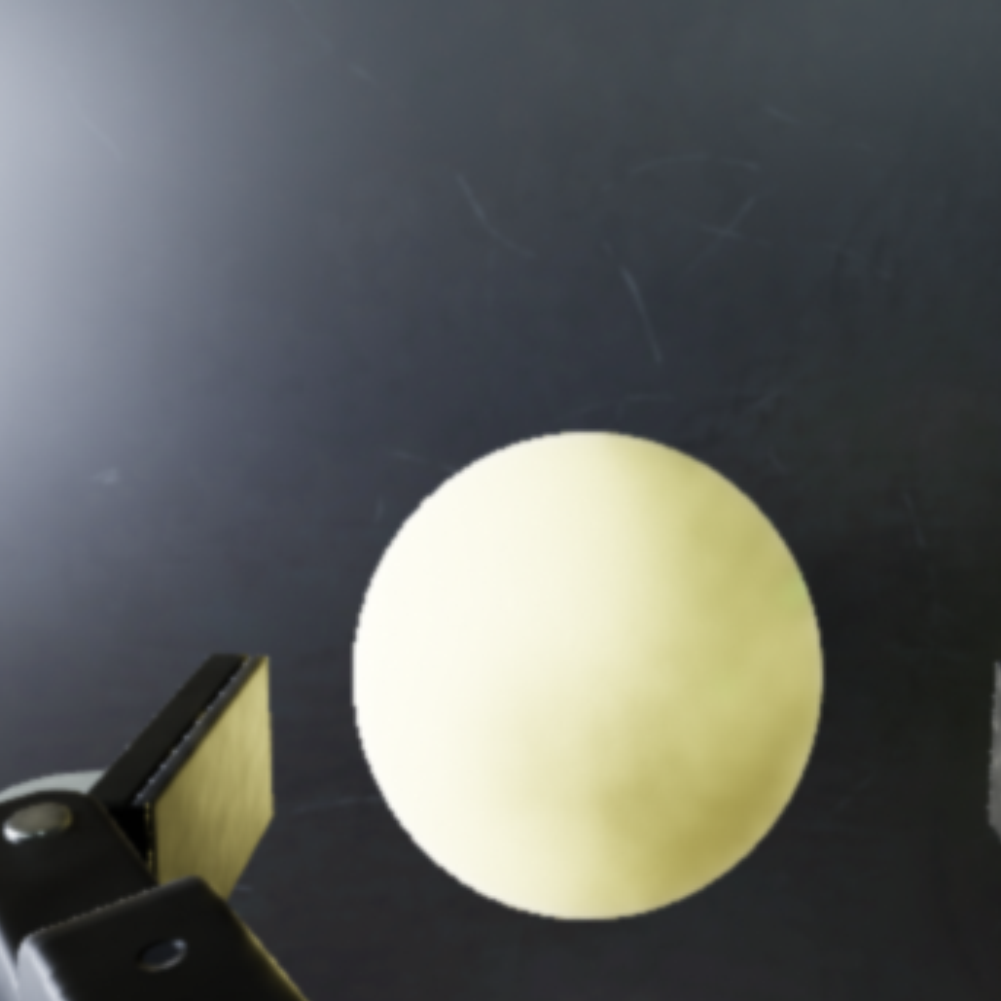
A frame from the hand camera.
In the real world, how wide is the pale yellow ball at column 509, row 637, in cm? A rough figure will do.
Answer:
7 cm
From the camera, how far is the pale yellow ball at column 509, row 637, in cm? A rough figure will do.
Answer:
14 cm
